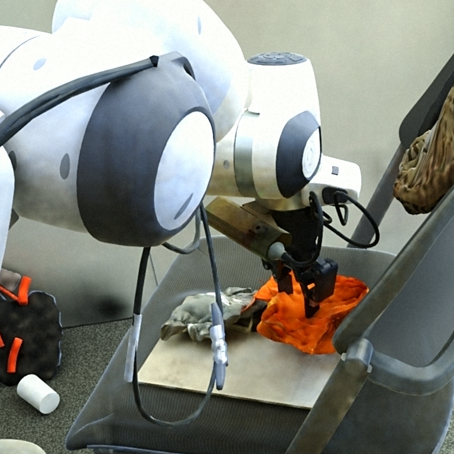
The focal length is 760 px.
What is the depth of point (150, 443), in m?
0.98
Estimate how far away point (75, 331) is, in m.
2.44
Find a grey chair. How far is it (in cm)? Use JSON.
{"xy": [421, 347], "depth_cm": 84.2}
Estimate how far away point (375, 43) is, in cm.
201.7
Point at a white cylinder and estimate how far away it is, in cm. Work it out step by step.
Pixel: (42, 392)
Edges: (20, 380), (56, 407)
Size in the image = √((56 − 20)² + (407 − 380)²) = 45 px
True size ≈ 12.8 cm
Depth = focal length × true size / size in the image = 760 × 12.8 / 45 = 216.2 cm
